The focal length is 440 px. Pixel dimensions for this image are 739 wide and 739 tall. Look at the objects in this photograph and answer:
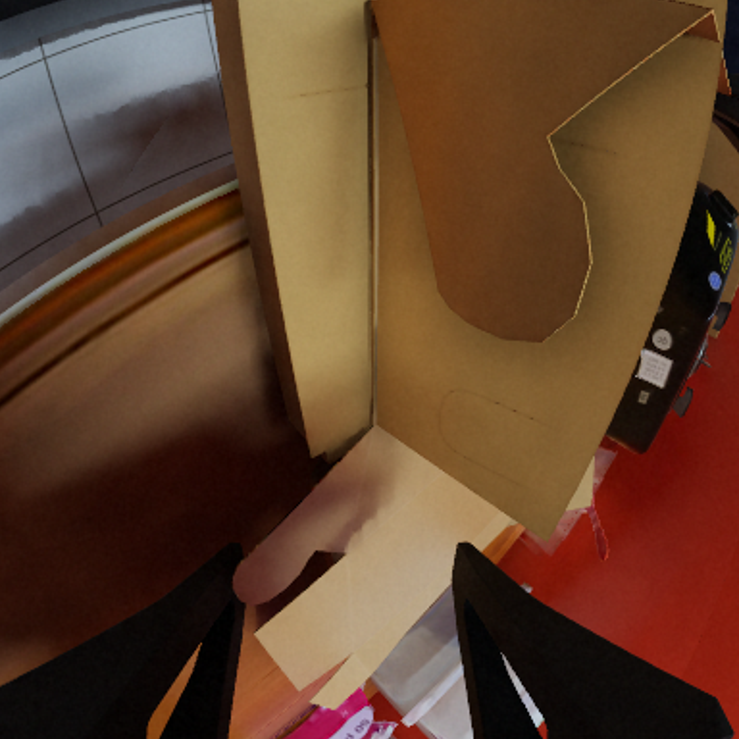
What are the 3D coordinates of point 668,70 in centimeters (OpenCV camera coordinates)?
(3.6, -3.7, 3.6)

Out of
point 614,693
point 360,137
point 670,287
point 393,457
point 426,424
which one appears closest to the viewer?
point 614,693

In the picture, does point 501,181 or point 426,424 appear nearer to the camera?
point 501,181

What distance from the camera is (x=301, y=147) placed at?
2.46 inches

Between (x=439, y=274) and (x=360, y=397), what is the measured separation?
46 mm

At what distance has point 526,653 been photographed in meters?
0.057

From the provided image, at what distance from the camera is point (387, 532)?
14.9 cm

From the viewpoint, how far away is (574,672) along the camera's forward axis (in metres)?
0.047

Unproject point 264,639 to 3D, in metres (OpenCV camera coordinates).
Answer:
(-0.034, 0.087, 0.121)

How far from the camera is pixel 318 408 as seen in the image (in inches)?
3.74

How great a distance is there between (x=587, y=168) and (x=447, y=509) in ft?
0.532

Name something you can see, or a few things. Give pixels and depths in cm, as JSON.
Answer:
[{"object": "brown cardboard box", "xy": [593, 168], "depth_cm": 5.0}]

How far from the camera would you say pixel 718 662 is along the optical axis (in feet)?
1.336

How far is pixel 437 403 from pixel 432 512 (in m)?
0.097

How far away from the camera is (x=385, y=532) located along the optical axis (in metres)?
0.148

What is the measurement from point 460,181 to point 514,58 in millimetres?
19

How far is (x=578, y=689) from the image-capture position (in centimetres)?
4.3

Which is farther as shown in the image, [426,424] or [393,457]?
[393,457]
